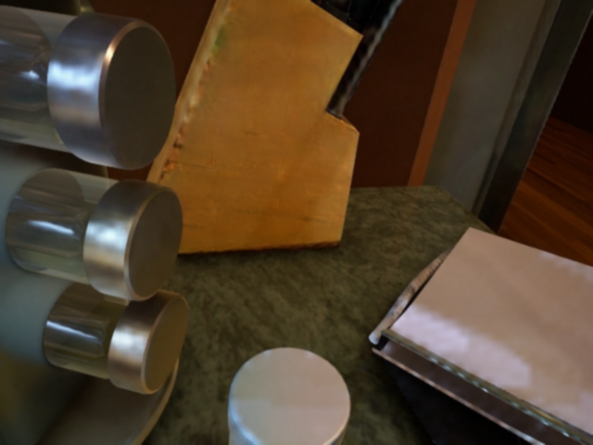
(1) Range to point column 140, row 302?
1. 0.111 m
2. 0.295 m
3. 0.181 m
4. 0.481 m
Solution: 3.
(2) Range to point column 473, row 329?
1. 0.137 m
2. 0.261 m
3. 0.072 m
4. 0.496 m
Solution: 2.
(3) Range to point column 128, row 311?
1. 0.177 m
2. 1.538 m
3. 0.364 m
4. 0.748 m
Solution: 1.
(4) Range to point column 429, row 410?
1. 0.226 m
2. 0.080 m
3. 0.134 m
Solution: 1.
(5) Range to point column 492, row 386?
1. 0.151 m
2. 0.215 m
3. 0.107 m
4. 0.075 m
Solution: 2.
